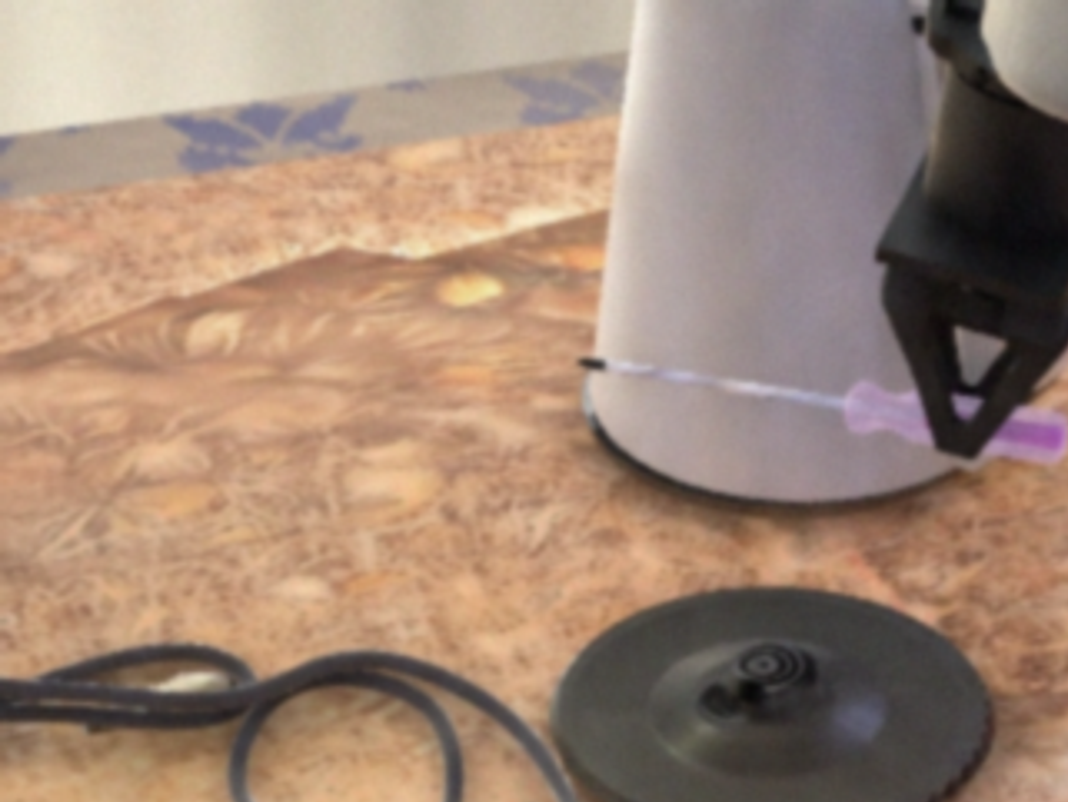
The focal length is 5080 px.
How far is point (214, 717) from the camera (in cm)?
179.5
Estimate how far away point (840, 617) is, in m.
1.85
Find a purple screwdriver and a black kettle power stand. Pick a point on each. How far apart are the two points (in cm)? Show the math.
Purple screwdriver: at (906, 420), depth ≈ 178.7 cm
Black kettle power stand: at (826, 707), depth ≈ 179.3 cm
Difference across the image ≈ 10.5 cm
Depth difference = 179.3 − 178.7 = 0.6 cm
Distance = √(difference across the image² + depth difference²) = √(10.5² + 0.6²) = 10.5 cm
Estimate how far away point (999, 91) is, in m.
1.68
